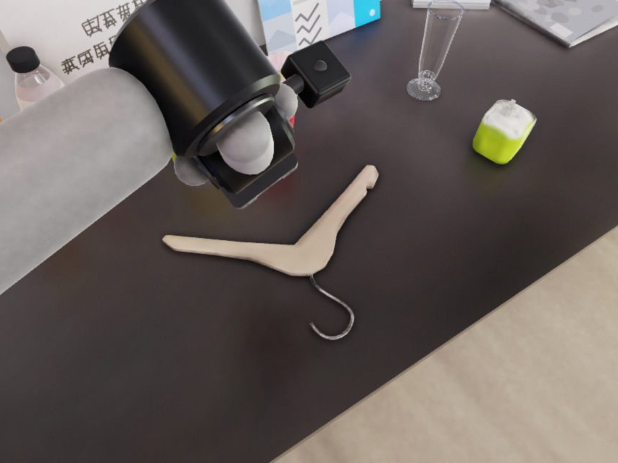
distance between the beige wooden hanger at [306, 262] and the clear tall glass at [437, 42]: 15.0 in
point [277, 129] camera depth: 10.3 in
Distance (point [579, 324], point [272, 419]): 47.8 in
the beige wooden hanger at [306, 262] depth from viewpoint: 23.3 in
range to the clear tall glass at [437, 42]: 27.1 in
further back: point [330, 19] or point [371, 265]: point [330, 19]
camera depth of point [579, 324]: 54.4 in
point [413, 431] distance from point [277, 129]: 44.6 in
